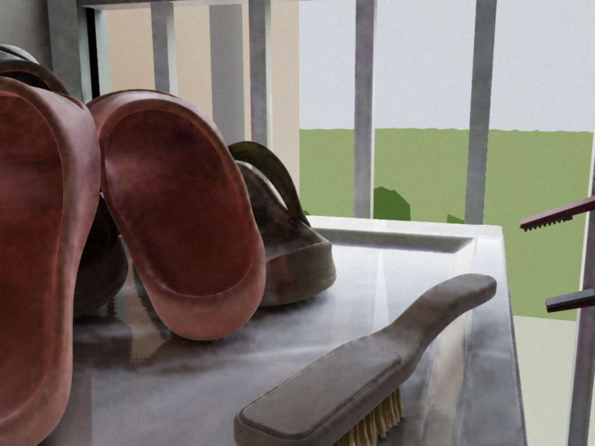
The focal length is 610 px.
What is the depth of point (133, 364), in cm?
31.4
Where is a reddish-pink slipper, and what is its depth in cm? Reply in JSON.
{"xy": [166, 151], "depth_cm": 46.7}
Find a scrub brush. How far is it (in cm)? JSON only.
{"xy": [352, 395], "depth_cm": 22.5}
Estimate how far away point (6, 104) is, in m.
0.395
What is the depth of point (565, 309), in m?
0.536
